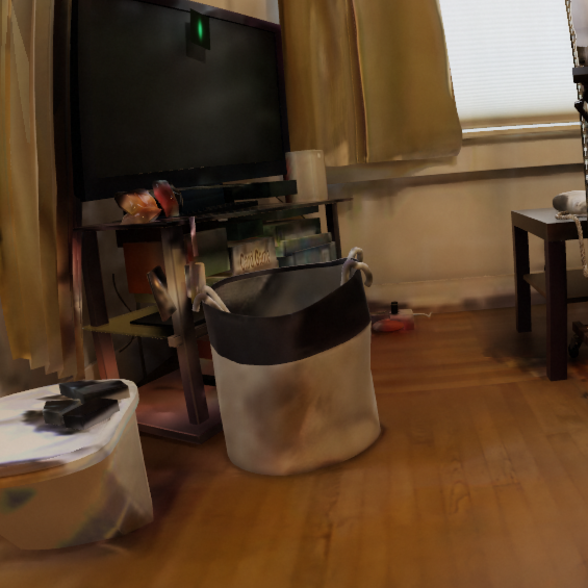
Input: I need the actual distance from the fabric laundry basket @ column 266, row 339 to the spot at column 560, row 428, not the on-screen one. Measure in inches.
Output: 28.0
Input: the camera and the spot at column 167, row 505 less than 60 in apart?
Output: yes
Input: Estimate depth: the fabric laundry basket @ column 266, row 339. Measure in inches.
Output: 41.4
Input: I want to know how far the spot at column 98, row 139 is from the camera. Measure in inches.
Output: 52.4
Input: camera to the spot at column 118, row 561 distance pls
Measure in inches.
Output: 34.4
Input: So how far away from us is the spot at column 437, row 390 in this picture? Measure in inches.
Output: 59.2
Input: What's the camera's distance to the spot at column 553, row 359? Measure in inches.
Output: 55.4
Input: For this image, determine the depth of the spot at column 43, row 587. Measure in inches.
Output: 31.1
